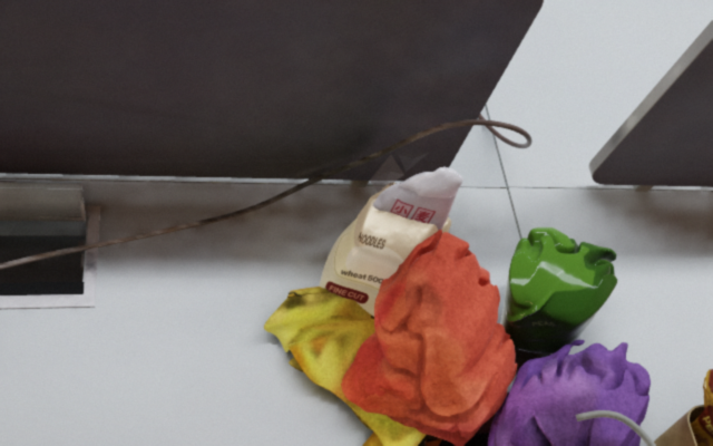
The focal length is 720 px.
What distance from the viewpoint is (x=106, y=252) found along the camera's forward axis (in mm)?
773

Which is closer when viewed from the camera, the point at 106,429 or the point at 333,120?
the point at 106,429

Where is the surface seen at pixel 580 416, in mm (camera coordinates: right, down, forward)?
(204, 175, 652)

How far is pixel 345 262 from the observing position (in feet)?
2.392

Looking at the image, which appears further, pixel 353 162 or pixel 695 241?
pixel 695 241

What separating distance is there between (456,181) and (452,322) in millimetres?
134

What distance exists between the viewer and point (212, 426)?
0.706 meters

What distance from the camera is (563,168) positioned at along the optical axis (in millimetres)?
981

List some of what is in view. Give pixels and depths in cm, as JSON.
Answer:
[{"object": "green packet", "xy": [556, 273], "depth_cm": 75.1}, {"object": "red cloth", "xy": [418, 378], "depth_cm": 70.5}]

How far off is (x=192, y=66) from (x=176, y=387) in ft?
1.032

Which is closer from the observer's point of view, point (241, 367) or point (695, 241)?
point (241, 367)

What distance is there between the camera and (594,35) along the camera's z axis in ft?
3.739

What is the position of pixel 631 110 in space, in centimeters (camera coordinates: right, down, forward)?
(40.9, -16.7, 107.0)

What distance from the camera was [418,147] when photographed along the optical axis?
82.3 centimetres

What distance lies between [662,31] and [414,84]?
662 mm

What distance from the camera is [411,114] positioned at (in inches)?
30.18

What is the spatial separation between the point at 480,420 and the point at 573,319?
144mm

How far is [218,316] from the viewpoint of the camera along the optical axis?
0.765 metres
